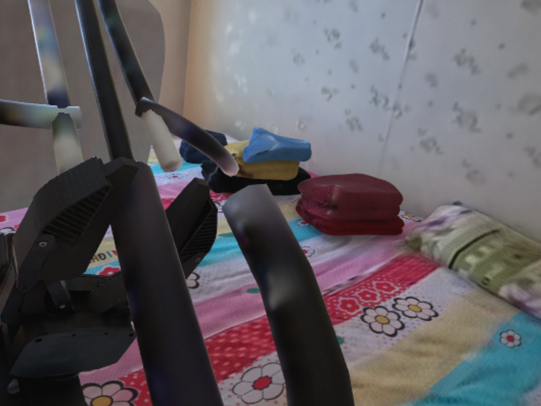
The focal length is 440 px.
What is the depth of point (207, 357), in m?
0.23
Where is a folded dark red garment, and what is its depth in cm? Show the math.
Position in the image: (357, 205)
Edge pixels: (301, 199), (401, 194)
Size in the image = √((401 - 301)² + (199 - 194)²) = 100 px
True size ≈ 28.1 cm
Distance = focal length × true size / size in the image = 440 × 28.1 / 100 = 123.6 cm
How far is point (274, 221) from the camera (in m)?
0.29
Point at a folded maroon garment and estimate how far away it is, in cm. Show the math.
Position in the image: (345, 228)
Edge pixels: (298, 214), (401, 232)
Size in the image = √((401 - 298)² + (232 - 214)²) = 105 px
True size ≈ 30.1 cm
Distance = focal length × true size / size in the image = 440 × 30.1 / 105 = 126.1 cm
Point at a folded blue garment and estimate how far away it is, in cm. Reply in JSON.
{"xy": [268, 149], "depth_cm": 133.4}
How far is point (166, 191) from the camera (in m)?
1.40
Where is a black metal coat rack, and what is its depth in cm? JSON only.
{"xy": [144, 240], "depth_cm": 24.9}
